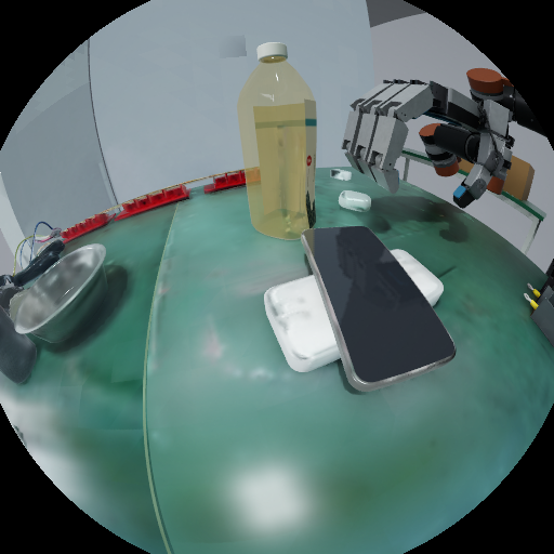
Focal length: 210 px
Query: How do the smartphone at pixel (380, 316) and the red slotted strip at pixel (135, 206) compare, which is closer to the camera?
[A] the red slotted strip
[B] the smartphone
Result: [B]
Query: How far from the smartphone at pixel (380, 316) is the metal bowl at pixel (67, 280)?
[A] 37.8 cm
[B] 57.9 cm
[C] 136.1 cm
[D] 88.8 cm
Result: [A]
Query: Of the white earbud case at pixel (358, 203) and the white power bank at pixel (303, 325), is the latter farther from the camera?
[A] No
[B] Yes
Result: [A]
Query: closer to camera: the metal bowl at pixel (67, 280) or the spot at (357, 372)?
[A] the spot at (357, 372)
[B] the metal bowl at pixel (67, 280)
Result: [A]
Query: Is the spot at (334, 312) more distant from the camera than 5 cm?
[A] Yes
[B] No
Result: [A]
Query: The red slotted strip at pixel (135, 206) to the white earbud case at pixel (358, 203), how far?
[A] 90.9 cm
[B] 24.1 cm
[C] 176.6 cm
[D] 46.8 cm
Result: [D]
